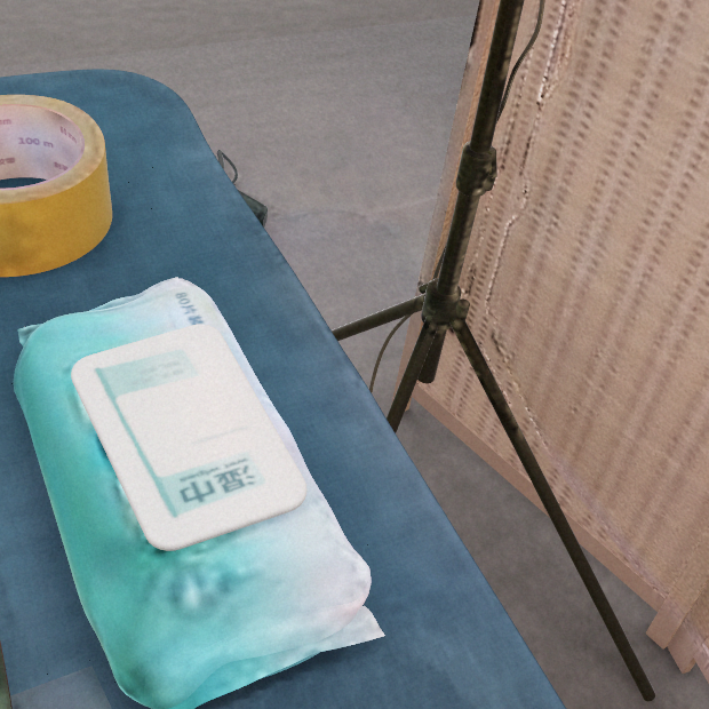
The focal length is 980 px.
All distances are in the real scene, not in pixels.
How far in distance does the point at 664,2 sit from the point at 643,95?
96 millimetres

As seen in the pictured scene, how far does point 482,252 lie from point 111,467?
2.889 feet

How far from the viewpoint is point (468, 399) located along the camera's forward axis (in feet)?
4.52

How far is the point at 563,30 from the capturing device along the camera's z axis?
3.177 feet

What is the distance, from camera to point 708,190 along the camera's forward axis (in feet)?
3.03

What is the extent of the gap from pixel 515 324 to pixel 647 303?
0.714 ft

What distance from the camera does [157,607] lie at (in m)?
0.36

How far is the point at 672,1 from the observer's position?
0.86 metres

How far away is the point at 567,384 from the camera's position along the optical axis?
120.6cm

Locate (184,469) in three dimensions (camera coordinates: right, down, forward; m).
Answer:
(-0.064, 0.043, 0.389)

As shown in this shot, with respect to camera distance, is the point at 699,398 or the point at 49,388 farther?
the point at 699,398

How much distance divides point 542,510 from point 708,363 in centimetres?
40.8

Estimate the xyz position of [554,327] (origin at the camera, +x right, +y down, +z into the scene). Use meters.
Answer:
(0.245, -0.033, 1.179)

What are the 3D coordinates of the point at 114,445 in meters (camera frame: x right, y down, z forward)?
(-0.091, 0.034, 0.393)

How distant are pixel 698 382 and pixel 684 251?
15.6cm

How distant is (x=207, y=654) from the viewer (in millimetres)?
358

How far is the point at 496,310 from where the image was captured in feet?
4.09

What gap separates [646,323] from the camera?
3.483ft

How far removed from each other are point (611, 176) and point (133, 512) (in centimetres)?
76.1
